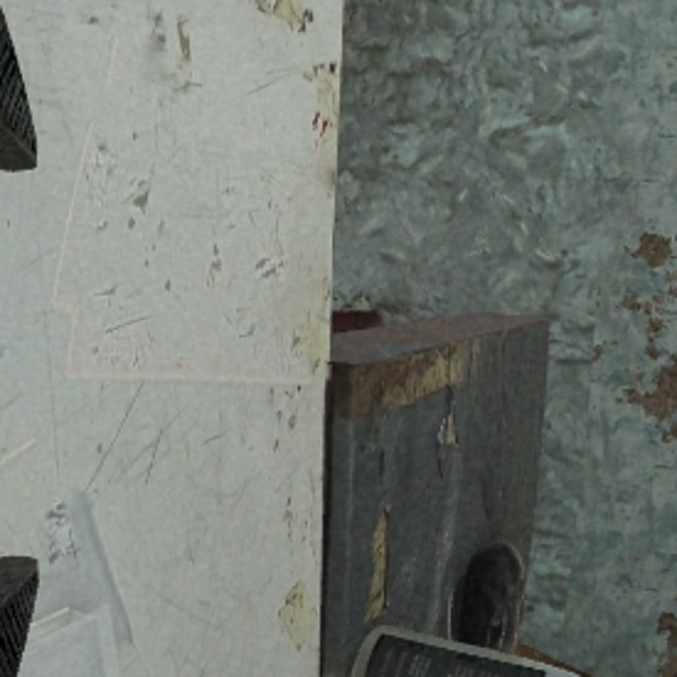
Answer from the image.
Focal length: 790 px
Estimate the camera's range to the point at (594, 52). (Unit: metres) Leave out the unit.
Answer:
1.27
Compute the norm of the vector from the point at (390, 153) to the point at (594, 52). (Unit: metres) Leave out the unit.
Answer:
0.43
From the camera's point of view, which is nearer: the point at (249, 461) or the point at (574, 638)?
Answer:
point at (249, 461)
